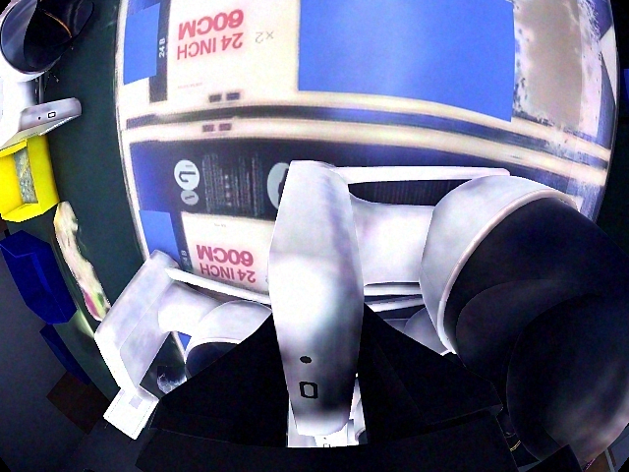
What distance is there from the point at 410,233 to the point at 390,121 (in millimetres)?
94

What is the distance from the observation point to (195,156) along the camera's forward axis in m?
0.222

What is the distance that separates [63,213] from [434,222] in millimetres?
501

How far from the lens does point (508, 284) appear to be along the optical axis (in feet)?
0.271

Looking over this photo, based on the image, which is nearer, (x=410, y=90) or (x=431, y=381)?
(x=431, y=381)

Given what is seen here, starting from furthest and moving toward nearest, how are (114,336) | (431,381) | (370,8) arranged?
(114,336), (370,8), (431,381)

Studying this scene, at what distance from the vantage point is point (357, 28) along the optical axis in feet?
0.509

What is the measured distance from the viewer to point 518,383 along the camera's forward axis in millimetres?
69

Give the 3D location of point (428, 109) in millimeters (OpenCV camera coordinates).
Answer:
(88, -97, 174)

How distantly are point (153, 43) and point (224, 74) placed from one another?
3.74 inches

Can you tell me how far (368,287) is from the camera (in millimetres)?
197

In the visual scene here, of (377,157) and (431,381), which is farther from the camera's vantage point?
(377,157)

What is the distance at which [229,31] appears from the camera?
0.167 meters

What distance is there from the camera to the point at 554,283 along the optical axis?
66 millimetres

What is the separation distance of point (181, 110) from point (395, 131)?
18.9 cm

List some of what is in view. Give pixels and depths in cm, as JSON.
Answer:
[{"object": "blue bin", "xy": [30, 253], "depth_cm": 29.9}, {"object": "white panel", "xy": [122, 411], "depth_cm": 44.3}]

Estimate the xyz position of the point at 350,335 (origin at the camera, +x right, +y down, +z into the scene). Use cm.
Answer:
(1.0, 2.7, 6.7)

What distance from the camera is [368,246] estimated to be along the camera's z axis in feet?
0.483
